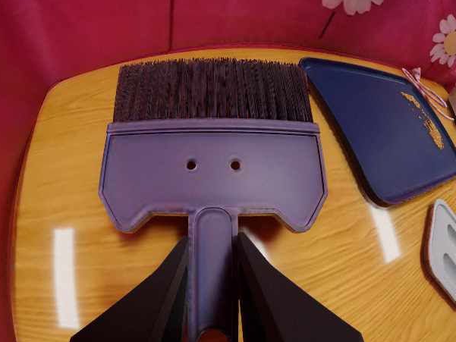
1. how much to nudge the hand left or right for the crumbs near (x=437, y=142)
0.365 m to the right
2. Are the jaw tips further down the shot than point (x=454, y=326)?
no
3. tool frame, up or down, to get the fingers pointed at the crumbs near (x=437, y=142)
up
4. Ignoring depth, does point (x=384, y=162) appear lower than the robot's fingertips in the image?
no
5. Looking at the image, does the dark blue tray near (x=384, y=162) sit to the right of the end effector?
yes
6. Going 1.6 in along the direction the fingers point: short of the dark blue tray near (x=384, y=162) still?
yes
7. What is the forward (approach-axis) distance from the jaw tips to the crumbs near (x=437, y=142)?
0.129 m
